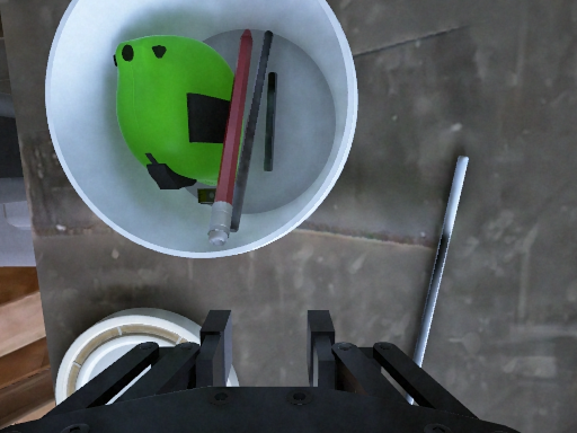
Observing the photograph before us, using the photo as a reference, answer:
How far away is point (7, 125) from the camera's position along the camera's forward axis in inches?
24.57

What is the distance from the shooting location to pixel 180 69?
17.0cm

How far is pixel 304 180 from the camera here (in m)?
0.23

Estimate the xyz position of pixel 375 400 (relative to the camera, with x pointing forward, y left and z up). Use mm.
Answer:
(79, -16, -35)

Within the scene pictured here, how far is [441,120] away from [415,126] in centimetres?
1.3

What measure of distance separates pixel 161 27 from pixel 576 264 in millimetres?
238

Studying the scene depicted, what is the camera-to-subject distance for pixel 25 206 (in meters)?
0.85

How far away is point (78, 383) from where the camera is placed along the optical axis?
9.82 inches

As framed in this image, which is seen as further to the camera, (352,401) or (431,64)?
(431,64)

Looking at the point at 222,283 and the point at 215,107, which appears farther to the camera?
the point at 222,283

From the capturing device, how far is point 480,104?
0.714 feet

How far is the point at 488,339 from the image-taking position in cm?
23.3

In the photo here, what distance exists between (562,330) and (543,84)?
13.0cm

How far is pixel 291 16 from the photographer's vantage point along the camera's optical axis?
0.587 ft

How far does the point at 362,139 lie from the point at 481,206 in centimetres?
7.3

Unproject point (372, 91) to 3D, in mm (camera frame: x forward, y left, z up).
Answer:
(222, -44, 66)

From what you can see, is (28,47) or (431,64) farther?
(28,47)
